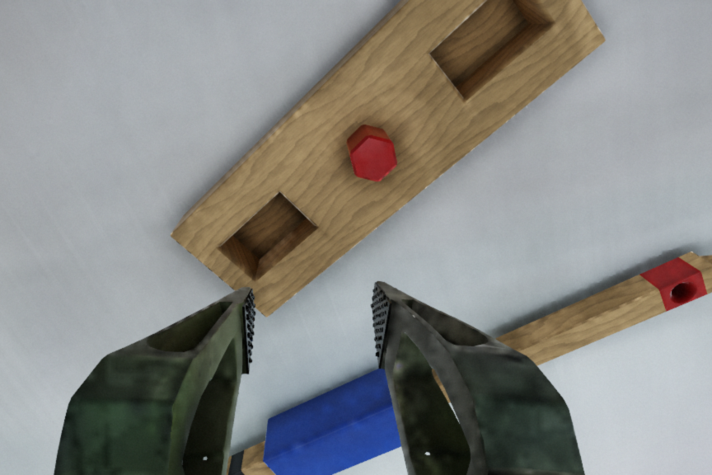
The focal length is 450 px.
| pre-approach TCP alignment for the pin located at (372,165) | Right by 2 centimetres, then up by 4 centimetres |
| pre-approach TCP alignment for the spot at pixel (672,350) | Right by 22 centimetres, then down by 9 centimetres |
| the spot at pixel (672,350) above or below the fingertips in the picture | Below |
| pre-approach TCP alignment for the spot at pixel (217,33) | Left by 4 centimetres, then up by 8 centimetres |
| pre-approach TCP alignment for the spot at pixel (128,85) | Left by 9 centimetres, then up by 6 centimetres |
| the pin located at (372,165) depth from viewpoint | 17 centimetres |
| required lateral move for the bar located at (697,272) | Right |
